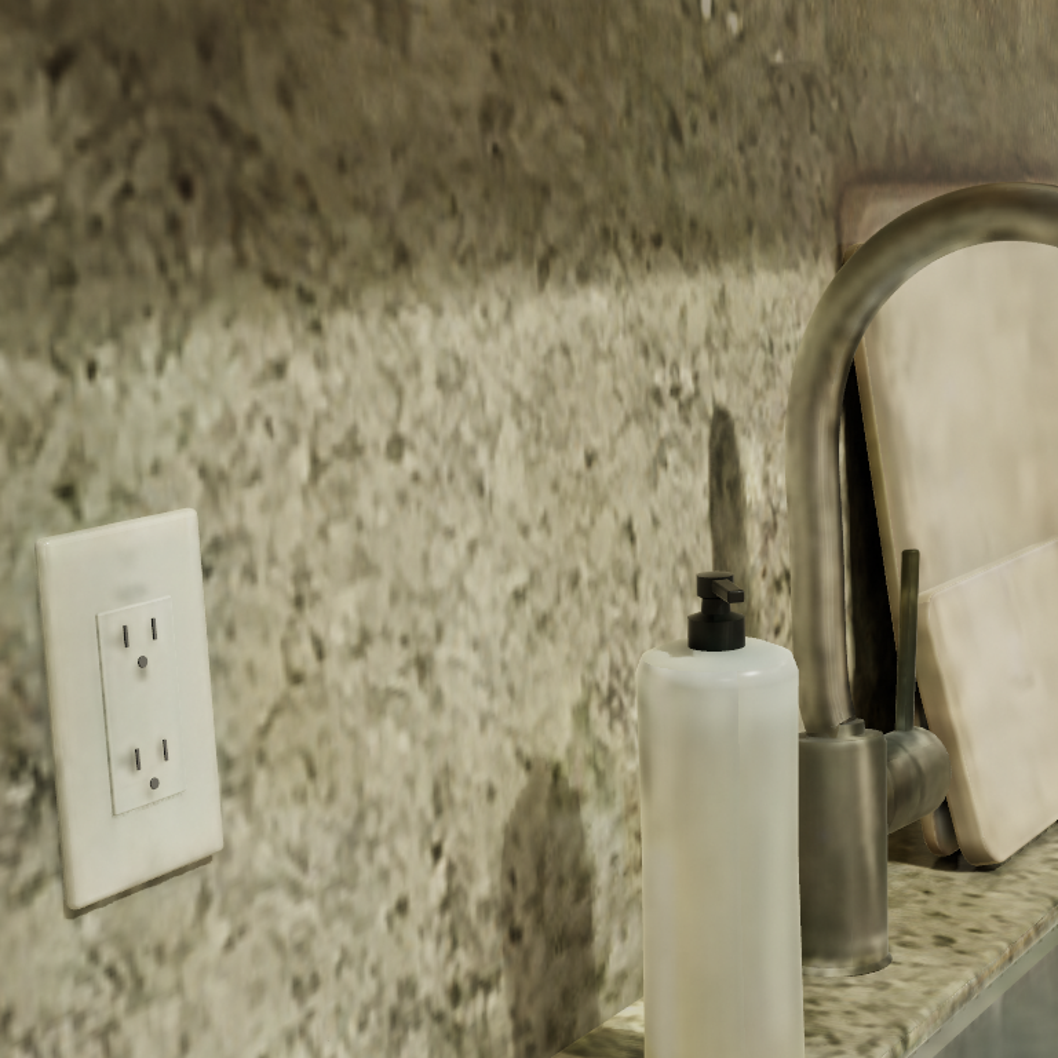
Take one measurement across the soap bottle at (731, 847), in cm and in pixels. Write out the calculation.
Physical size ≈ 6.1 cm
Endpoints: (642, 849), (797, 846)
Size in pixels = sqrt((797 - 642)^2 + (849 - 846)^2) = 155 px
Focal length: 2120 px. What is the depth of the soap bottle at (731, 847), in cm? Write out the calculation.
Distance from the camera = focal length * physical size / size in pixels = 2120 * 6.1 / 155 = 83.4 cm
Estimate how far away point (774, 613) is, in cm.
106.5
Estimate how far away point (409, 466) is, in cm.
80.0
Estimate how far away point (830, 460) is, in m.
0.97
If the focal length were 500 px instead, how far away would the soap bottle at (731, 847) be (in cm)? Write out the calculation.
Distance from the camera = focal length * physical size / size in pixels = 500 * 6.1 / 155 = 19.7 cm
